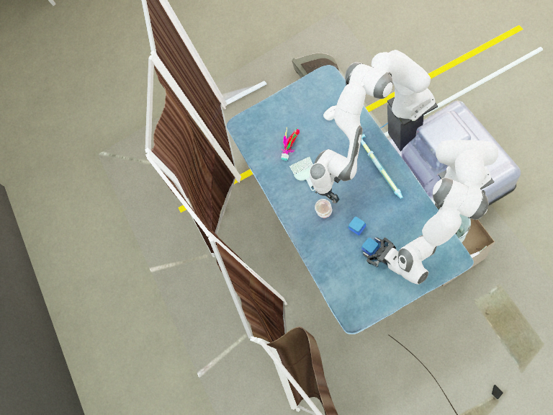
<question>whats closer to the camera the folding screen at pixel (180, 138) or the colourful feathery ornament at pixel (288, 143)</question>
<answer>folding screen</answer>
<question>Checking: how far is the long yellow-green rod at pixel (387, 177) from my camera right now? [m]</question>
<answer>2.71</answer>
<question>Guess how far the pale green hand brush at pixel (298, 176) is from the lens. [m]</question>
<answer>2.83</answer>
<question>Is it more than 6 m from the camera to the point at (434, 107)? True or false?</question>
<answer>False.</answer>
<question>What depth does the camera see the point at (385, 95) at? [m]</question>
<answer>2.27</answer>
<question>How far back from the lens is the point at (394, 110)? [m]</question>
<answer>2.82</answer>
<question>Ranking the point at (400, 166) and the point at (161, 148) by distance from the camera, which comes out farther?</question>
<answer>point at (400, 166)</answer>
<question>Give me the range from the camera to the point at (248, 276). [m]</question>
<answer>2.48</answer>
